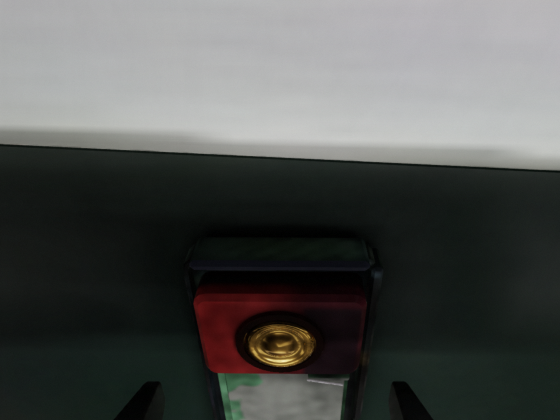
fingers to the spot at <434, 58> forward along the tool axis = 20mm
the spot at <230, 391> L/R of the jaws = left
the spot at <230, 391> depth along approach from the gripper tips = 12mm
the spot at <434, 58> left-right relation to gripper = right
